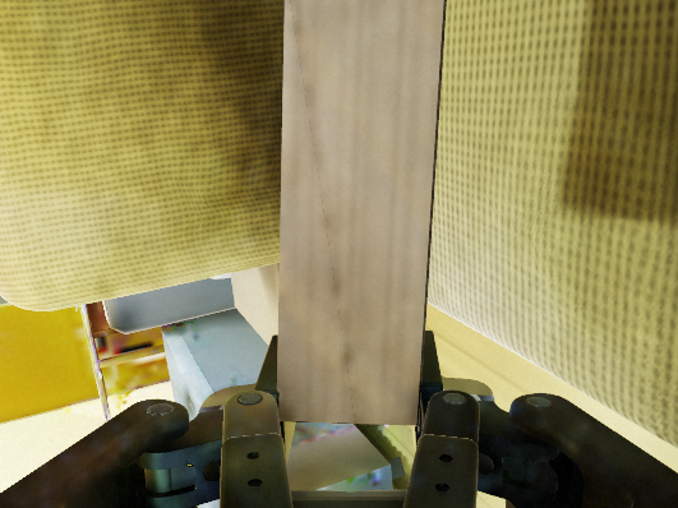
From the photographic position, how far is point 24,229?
63.9cm

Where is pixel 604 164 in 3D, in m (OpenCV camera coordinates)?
(0.115, -0.039, 0.304)

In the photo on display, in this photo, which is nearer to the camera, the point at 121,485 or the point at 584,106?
the point at 121,485

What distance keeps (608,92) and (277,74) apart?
0.439 meters

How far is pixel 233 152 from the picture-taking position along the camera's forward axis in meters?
0.690

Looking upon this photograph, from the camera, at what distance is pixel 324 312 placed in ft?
0.532

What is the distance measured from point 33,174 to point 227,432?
55.7cm

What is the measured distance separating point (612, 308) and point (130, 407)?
0.223m

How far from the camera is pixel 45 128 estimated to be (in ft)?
2.066

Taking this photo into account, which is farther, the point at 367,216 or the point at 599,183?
the point at 599,183

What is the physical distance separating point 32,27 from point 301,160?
1.807 feet

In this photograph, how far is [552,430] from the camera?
14.2 cm

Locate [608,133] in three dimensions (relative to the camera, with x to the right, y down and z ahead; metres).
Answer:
(0.116, -0.052, 0.301)

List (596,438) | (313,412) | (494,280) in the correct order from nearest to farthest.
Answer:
(596,438)
(313,412)
(494,280)

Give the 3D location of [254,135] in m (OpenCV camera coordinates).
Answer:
(-0.082, -0.115, 0.694)

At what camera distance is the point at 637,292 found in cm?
29.0

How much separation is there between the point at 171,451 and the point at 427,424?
5.4 centimetres

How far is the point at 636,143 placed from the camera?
28.6 centimetres

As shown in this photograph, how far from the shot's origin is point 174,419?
0.151 meters

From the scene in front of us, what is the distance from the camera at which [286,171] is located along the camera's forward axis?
15.5 centimetres

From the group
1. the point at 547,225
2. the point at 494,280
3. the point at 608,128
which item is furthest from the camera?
the point at 494,280

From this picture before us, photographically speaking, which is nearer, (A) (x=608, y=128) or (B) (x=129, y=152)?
(A) (x=608, y=128)

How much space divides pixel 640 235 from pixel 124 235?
50.3cm
